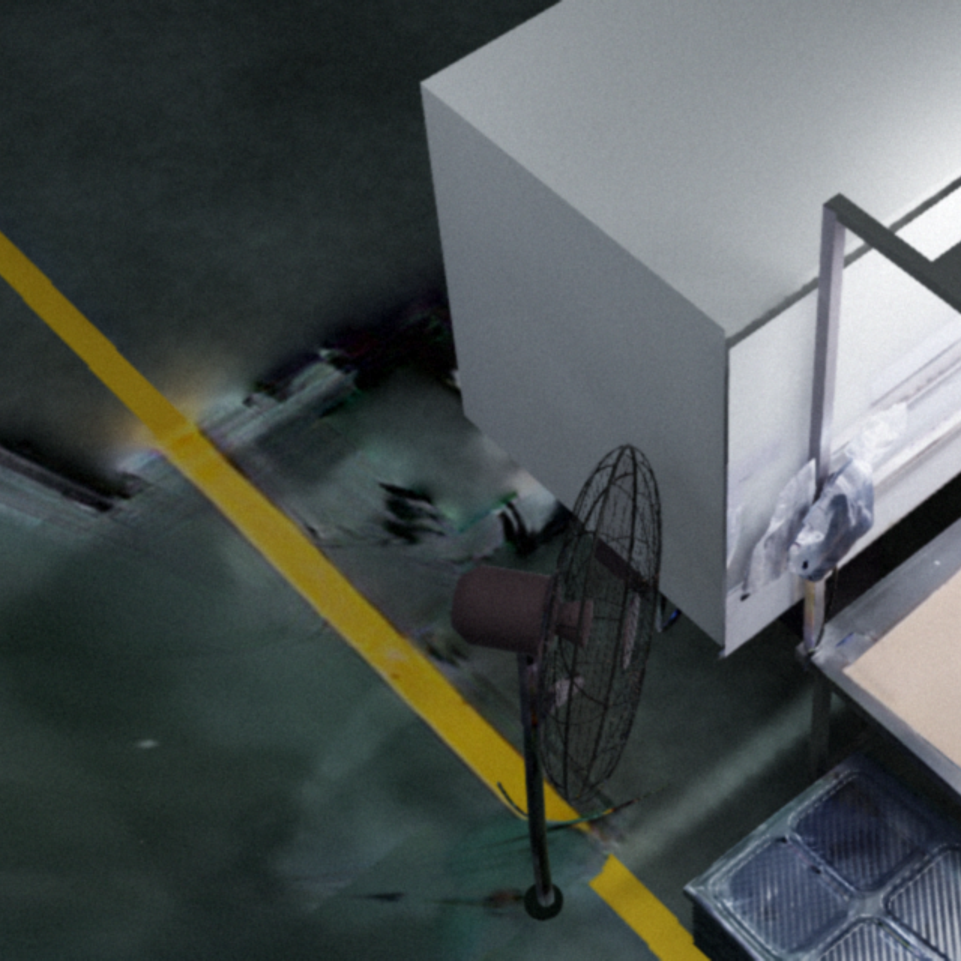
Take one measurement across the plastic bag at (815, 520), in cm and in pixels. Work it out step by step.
Physical size ≈ 46.4 cm
Endpoints: (740, 602), (905, 424)
Size in the image = √((905 - 740)² + (602 - 424)²) = 243 px
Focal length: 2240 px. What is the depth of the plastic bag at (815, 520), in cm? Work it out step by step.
Depth = focal length · physical size / size in the image = 2240 · 46.4 / 243 = 427.7 cm
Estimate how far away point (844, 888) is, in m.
4.552
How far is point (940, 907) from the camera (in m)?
4.537
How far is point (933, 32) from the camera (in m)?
4.249
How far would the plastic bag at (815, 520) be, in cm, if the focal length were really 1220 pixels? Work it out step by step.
Depth = focal length · physical size / size in the image = 1220 · 46.4 / 243 = 233.0 cm
